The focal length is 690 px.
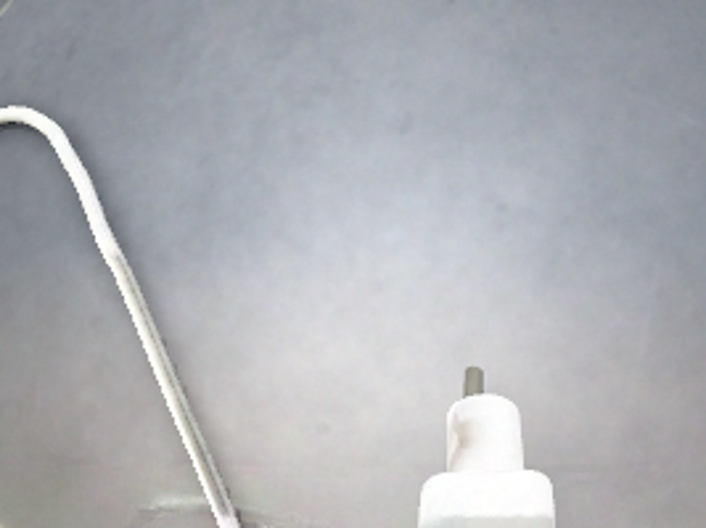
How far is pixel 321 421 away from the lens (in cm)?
20.3

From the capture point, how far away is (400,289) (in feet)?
0.695

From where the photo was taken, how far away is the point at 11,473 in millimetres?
213

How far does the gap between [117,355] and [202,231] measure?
49mm

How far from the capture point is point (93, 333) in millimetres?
223

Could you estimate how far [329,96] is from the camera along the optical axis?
236 millimetres

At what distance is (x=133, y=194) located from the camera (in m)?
0.236

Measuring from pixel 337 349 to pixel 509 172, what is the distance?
79 millimetres

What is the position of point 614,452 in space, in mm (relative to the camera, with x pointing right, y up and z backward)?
(77, -55, -188)

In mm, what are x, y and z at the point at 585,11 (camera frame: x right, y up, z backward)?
(81, 96, -234)

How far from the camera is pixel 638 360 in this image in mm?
195

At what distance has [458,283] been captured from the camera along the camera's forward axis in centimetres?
21.0

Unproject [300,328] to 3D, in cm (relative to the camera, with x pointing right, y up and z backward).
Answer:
(-1.6, -2.0, -21.3)

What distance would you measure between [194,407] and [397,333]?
68mm

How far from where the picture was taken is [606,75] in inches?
8.87
